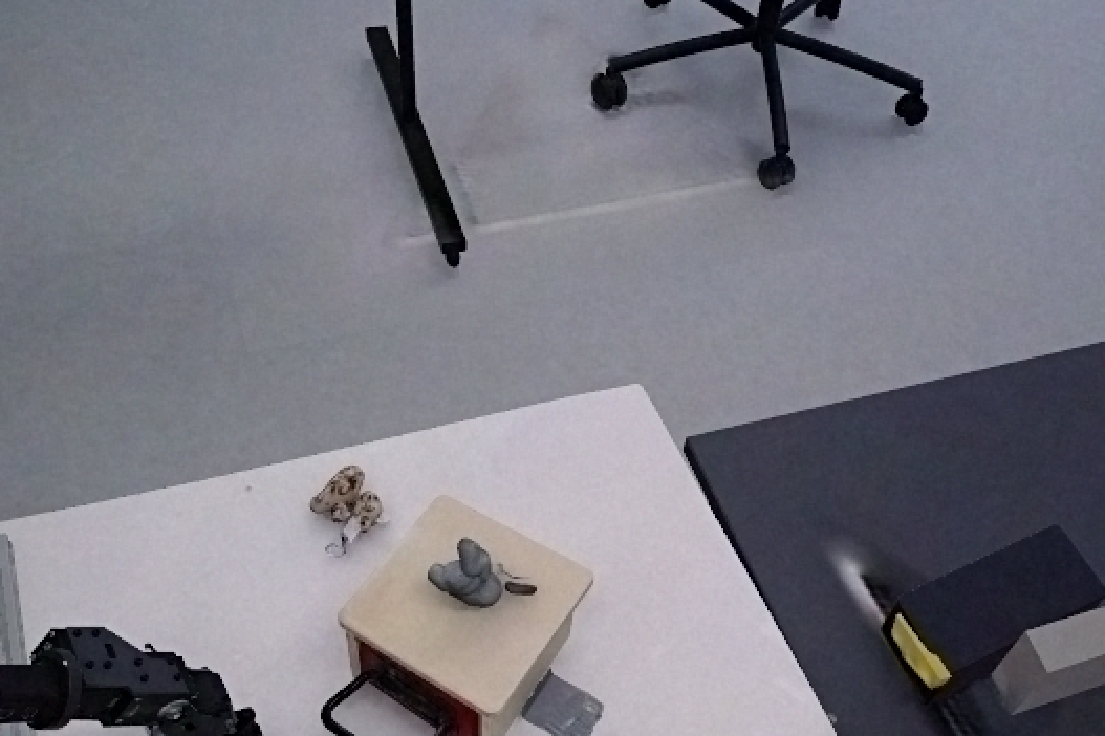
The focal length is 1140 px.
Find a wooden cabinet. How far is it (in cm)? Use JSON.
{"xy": [514, 655], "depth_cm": 88.6}
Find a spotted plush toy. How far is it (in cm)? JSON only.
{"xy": [338, 495], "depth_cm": 105.1}
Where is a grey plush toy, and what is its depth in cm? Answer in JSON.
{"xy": [481, 583], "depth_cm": 89.0}
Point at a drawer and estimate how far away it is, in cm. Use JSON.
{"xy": [416, 699], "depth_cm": 91.2}
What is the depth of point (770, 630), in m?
1.043
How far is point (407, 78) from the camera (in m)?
2.378
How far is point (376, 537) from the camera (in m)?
1.061
